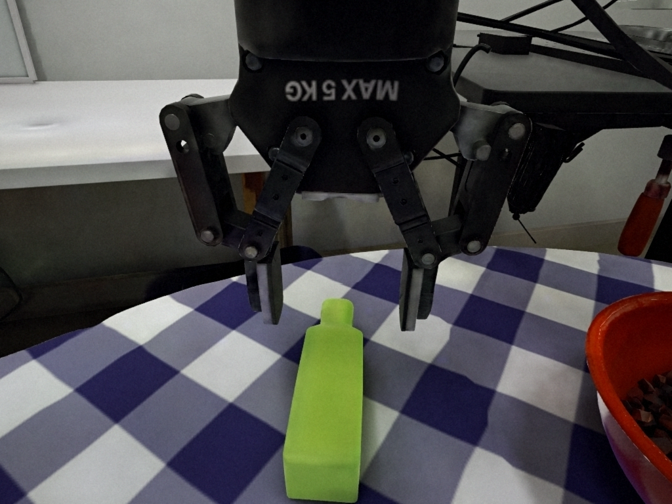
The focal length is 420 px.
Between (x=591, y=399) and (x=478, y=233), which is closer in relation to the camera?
(x=478, y=233)

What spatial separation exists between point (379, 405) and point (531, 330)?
127mm

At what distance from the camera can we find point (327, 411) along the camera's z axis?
7.52 inches

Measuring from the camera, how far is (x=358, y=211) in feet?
5.188

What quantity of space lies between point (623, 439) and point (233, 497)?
165 mm

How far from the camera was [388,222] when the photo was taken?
1640mm

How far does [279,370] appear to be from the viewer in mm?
253

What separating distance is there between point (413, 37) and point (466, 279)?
25.0cm

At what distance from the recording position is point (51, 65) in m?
1.119

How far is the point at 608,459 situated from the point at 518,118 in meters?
0.173

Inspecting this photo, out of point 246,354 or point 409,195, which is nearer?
point 409,195

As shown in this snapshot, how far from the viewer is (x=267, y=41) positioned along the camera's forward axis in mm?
125

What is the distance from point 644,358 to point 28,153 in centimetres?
72.1

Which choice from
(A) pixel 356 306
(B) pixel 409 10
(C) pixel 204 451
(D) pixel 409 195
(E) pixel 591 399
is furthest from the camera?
(A) pixel 356 306

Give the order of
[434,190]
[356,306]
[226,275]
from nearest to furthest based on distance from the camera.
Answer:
[356,306]
[226,275]
[434,190]

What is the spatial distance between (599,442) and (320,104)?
0.214m

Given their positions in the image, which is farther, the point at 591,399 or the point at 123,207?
the point at 123,207

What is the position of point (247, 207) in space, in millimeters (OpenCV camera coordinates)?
(-285, -143, 1360)

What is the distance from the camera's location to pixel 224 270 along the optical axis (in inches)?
38.61

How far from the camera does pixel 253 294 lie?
200mm

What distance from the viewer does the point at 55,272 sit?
1.397 meters

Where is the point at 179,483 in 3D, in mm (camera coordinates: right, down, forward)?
(-71, 106, 192)

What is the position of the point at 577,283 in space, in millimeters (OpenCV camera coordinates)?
(194, 26, 338)
